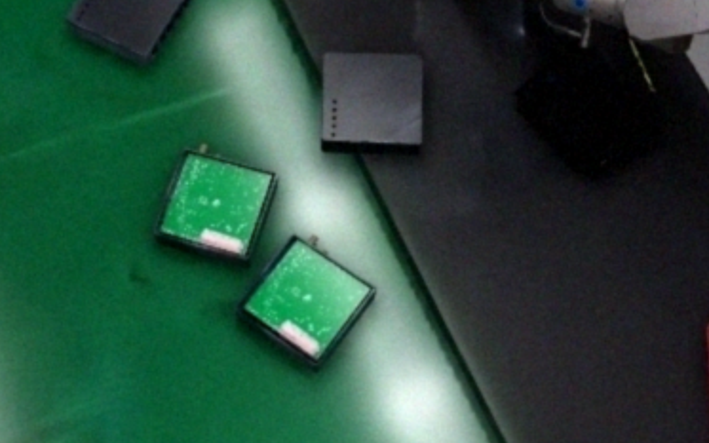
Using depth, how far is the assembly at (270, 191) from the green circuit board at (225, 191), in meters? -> The vector from the assembly at (270, 191) to the green circuit board at (225, 191) has a length of 0.05 m.
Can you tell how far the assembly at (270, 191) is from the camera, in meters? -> The assembly at (270, 191) lies at roughly 1.53 m from the camera.
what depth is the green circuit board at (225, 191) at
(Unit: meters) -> The green circuit board at (225, 191) sits 1.54 m from the camera.
